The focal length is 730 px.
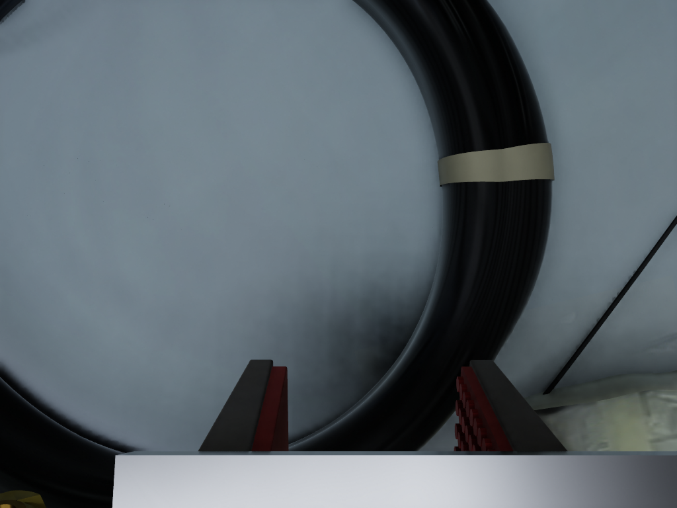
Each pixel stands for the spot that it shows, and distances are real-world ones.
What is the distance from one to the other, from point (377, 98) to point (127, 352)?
0.555 feet

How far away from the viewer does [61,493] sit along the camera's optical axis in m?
0.301

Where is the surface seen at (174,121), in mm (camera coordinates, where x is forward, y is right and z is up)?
(344, -78, 63)

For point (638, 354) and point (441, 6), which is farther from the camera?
point (638, 354)

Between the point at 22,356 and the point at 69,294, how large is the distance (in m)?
0.038

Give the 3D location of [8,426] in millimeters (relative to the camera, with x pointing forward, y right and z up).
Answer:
(318, -144, -75)

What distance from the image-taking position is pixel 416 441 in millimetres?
301

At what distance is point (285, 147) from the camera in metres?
0.344

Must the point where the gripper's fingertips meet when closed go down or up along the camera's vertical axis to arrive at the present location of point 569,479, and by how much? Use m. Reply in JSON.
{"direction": "up", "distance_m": 0.027}

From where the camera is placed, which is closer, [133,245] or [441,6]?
[441,6]

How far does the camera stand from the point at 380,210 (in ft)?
1.132

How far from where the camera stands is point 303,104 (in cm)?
34.3

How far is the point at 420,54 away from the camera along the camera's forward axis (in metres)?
0.307

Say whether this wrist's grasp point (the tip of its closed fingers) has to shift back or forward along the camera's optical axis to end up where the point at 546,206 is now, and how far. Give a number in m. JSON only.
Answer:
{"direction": "forward", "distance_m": 0.165}

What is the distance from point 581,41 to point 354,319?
0.553 ft

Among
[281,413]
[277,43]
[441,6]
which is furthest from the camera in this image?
[277,43]

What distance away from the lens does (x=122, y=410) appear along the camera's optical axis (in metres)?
0.349

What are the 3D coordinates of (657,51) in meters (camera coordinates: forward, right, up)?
(0.342, 0.150, 0.095)

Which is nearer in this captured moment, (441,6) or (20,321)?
(441,6)

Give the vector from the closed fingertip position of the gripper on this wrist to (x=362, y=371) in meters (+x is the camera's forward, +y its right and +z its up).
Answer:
(0.199, 0.005, -0.023)

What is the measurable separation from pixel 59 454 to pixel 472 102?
0.232m

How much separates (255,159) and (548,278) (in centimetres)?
15.0

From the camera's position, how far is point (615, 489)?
0.022m

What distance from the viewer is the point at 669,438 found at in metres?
0.315

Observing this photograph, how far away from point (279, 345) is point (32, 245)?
127 mm

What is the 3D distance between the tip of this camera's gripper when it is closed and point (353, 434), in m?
0.160

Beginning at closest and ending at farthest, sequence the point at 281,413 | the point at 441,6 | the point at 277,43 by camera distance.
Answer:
the point at 281,413, the point at 441,6, the point at 277,43
